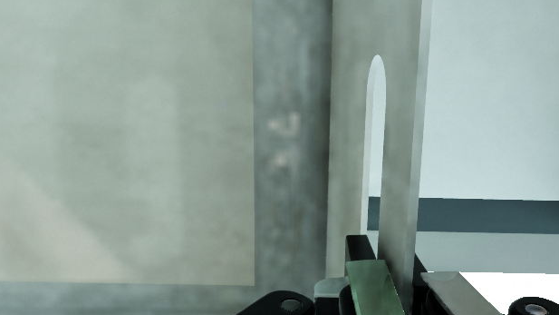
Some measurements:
> Less than 60 cm from the camera: is that where the surface at <139, 120> is? Return a boolean.
true
> Tell me the distance from the viewpoint to the surface at <390, 147>.
14.8 cm
> How far off is the surface at <500, 236> from whoever took this picture?
170.9 cm
> In terms of depth, which comes first from the camera: the surface at <542, 52> or the surface at <134, 287>?
the surface at <134, 287>
> Give me the difference in range between the surface at <7, 132> and the surface at <275, 300>, the first being farther.
15.8 cm
> How long would a straight line from the surface at <275, 300> to the surface at <139, 120> be?
18.2 cm
> The surface at <390, 147> and the surface at <500, 236>: distance?
175.1 cm
